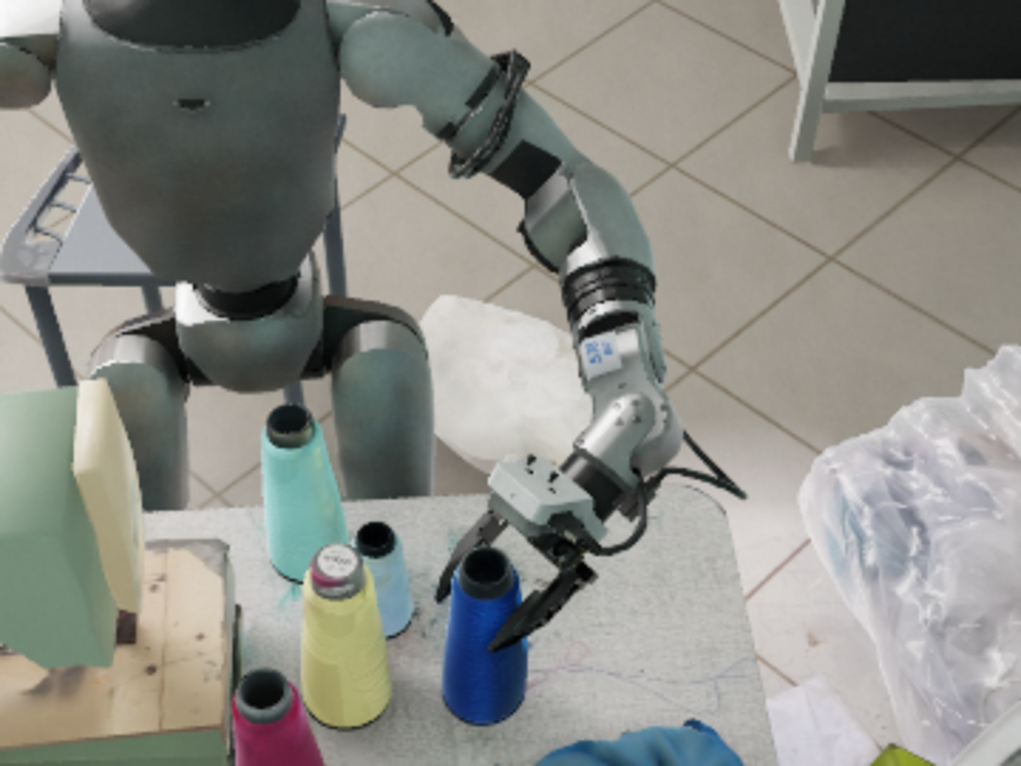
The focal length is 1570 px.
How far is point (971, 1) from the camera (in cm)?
234.8
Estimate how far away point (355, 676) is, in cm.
114.2
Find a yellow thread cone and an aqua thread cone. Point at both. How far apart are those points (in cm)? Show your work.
Yellow thread cone: at (336, 631), depth ~ 110.0 cm
Aqua thread cone: at (304, 475), depth ~ 118.5 cm
Gap across the image ~ 11.6 cm
Depth gap = 118.5 - 110.0 = 8.5 cm
Total distance = sqrt(gap across the image**2 + depth gap**2) = sqrt(11.6**2 + 8.5**2) = 14.4 cm
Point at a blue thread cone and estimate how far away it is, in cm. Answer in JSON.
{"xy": [472, 685], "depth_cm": 112.1}
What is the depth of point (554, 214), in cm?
113.5
